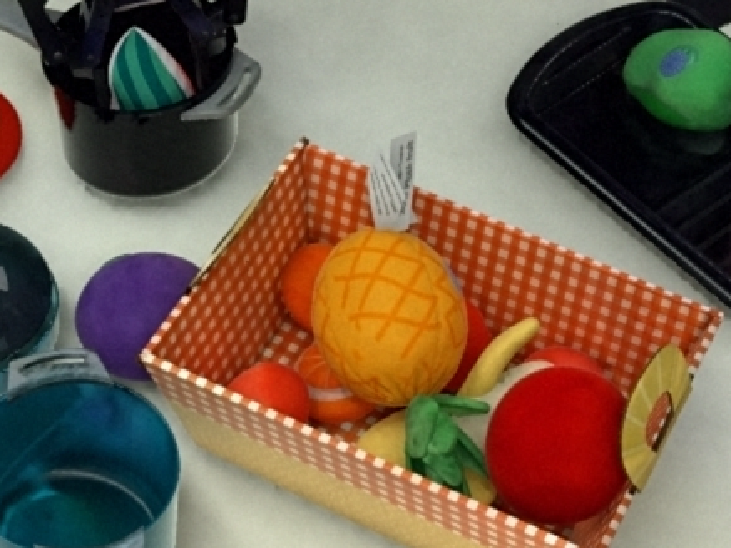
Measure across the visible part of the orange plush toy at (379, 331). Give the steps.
Actual size ≈ 8.1 cm
Edge pixels: (319, 349), (465, 307)
Apparent size = √((465 − 319)² + (349 − 307)²) = 152 px
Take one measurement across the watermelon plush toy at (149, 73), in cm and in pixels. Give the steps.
Actual size ≈ 4.2 cm
Edge pixels: (147, 35), (152, 108)
Apparent size = √((152 − 147)² + (108 − 35)²) = 73 px
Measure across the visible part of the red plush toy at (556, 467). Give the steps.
Actual size ≈ 8.3 cm
Edge pixels: (556, 366), (556, 526)
Apparent size = 526 − 366 = 160 px
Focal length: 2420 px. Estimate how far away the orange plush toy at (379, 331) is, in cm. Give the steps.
Distance = focal length × actual size ÷ apparent size = 2420 × 8.1 ÷ 152 = 129.0 cm
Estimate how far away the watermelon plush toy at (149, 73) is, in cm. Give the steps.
Distance = focal length × actual size ÷ apparent size = 2420 × 4.2 ÷ 73 = 139.2 cm
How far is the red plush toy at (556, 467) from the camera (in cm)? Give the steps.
Distance = focal length × actual size ÷ apparent size = 2420 × 8.3 ÷ 160 = 125.5 cm
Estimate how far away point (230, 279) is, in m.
1.33
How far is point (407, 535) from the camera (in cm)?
130.3
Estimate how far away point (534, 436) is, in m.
1.23
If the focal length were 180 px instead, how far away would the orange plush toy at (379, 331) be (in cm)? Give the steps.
Distance = focal length × actual size ÷ apparent size = 180 × 8.1 ÷ 152 = 9.6 cm
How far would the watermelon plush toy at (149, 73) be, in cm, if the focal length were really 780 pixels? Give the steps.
Distance = focal length × actual size ÷ apparent size = 780 × 4.2 ÷ 73 = 44.9 cm
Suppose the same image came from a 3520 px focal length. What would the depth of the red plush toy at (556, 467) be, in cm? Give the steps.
Distance = focal length × actual size ÷ apparent size = 3520 × 8.3 ÷ 160 = 182.6 cm
